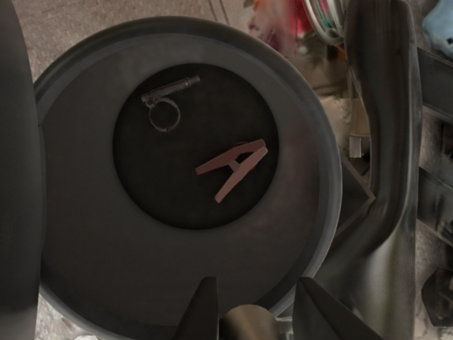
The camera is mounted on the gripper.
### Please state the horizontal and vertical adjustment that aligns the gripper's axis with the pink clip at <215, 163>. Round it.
The in-plane displacement from the gripper axis to the pink clip at <215, 163> amounts to 1 cm left and 8 cm down.

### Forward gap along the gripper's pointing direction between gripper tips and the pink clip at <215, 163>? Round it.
The gripper's remaining advance to be level with the pink clip at <215, 163> is 23 cm.

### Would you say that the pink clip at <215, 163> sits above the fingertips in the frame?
Yes.

